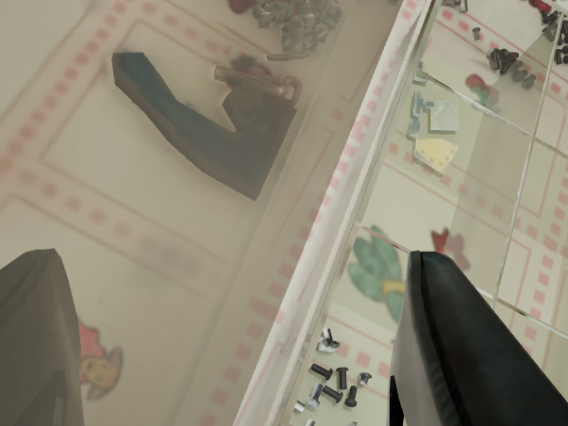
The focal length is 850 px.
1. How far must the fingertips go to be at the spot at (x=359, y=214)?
approximately 13.0 cm
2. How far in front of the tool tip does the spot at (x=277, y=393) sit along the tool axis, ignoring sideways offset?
approximately 5.8 cm
